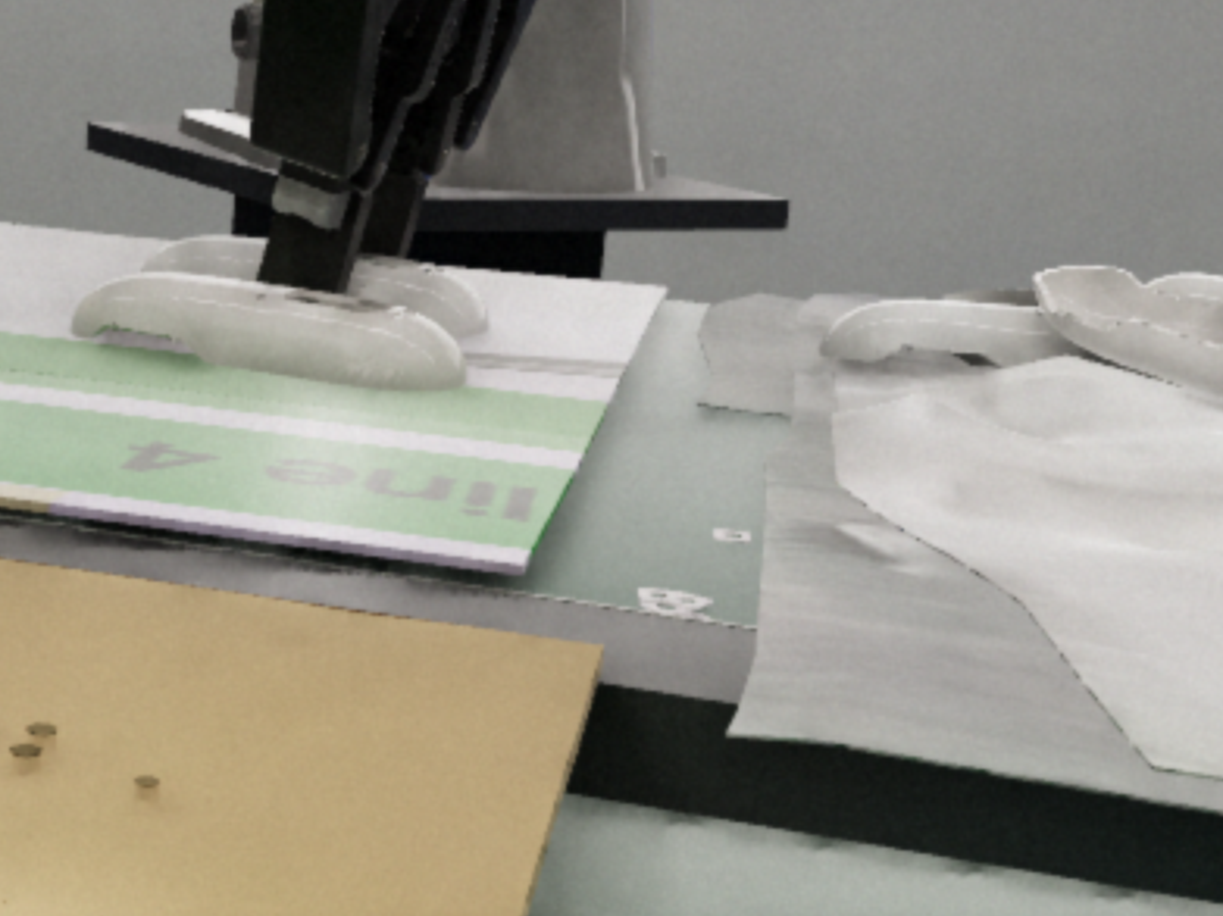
Give the true size of the white plastic housing at <254, 332> along its longest axis. Use mm. Answer: 94 mm
Measure how far the white plastic housing at <254, 332> and the grey sheet at <749, 342> are from each other. Use mm. Answer: 174 mm
depth of the grey sheet at <749, 342>
Use mm. Answer: 630 mm
